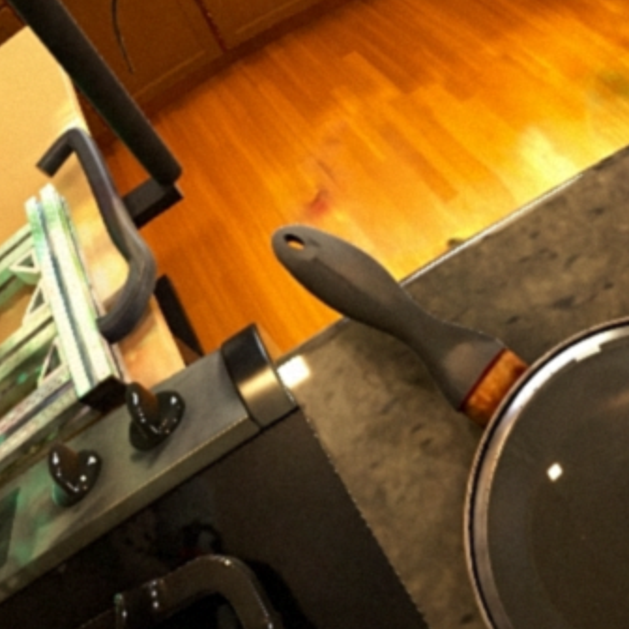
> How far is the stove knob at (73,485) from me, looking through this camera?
That's 36.0 cm.
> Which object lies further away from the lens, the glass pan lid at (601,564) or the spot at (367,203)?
The spot at (367,203).
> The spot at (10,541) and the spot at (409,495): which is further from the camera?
the spot at (10,541)
